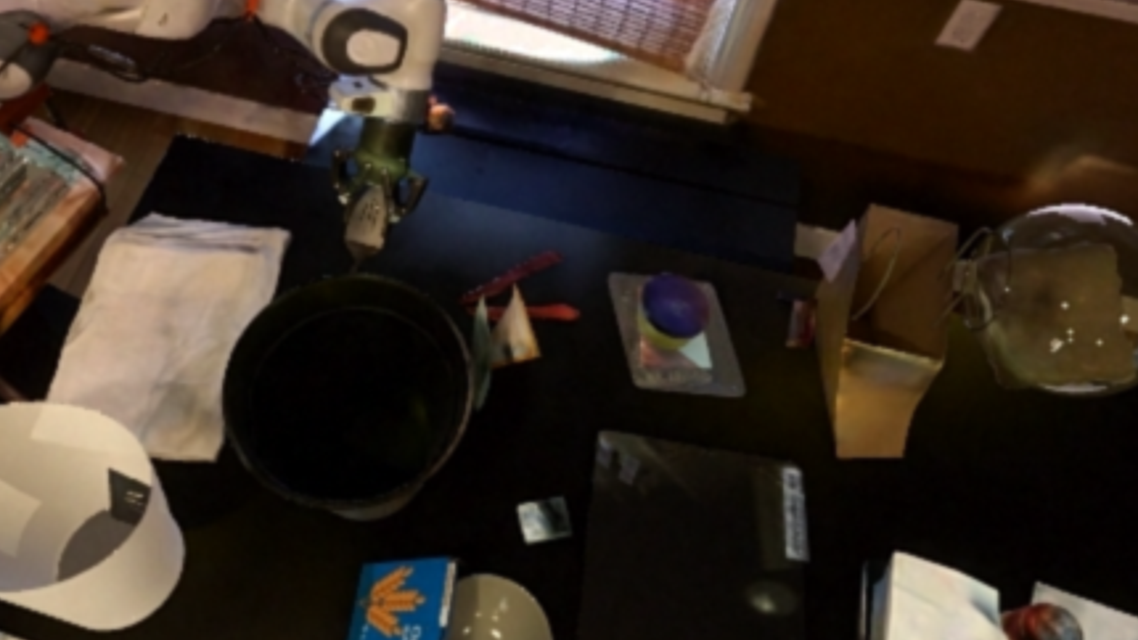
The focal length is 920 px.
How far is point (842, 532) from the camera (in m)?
1.251
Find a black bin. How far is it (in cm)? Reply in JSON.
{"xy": [358, 390], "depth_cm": 128.5}
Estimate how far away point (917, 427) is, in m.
1.338
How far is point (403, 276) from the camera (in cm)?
142.6
